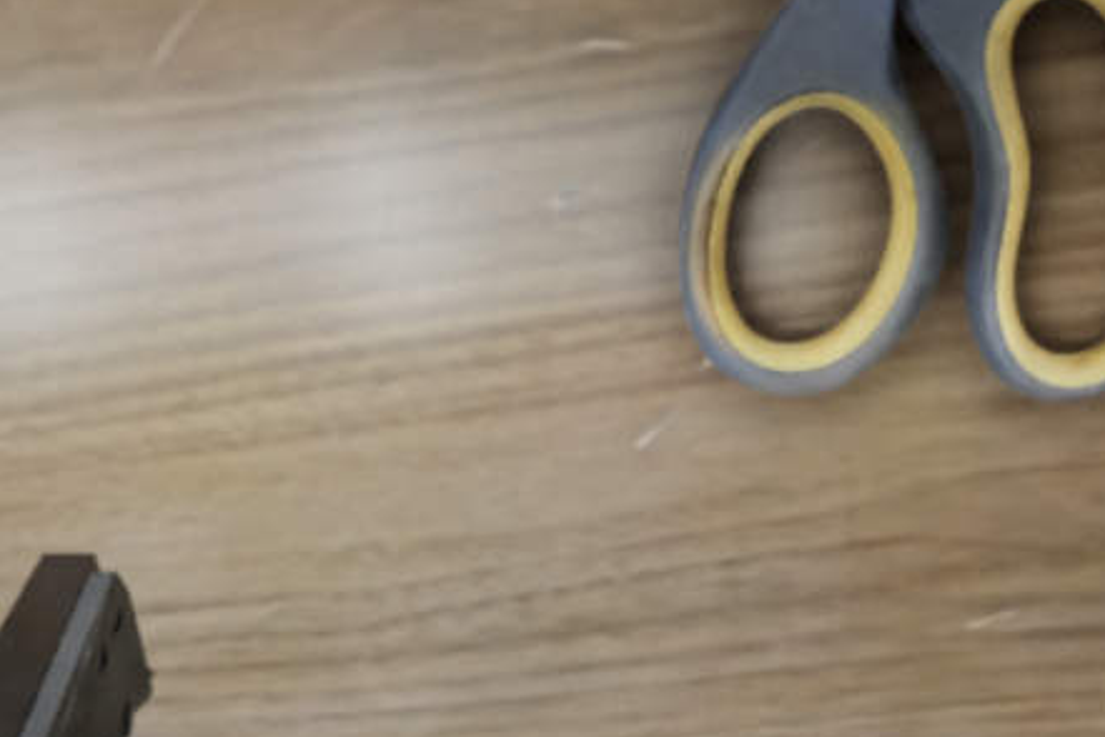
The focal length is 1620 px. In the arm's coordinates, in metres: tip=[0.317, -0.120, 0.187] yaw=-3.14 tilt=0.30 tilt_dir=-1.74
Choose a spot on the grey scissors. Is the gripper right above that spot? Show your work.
Grey scissors: pixel (958, 11)
Going straight down, the gripper lands at: (621, 246)
Gap right in the image ~ 0.051 m
Gap up in the image ~ 0.038 m
Image right, in the arm's axes = (cos(yaw), sin(yaw)) = (cos(-3.14), sin(-3.14)) = (-1.000, -0.002)
Image up, in the arm's axes = (-sin(yaw), cos(yaw)) = (0.002, -1.000)
Move = gap right * image right + gap up * image up = 0.051 * (-1.000, -0.002) + 0.038 * (0.002, -1.000) = (-0.051, -0.038) m
Target = tip + move = (0.317, -0.120) + (-0.051, -0.038) = (0.266, -0.158) m
Distance to move = sqrt((-0.051)**2 + (-0.038)**2) = 0.064 m
Lined up (within 0.02 m)? 0.064 >= 0.02, so no
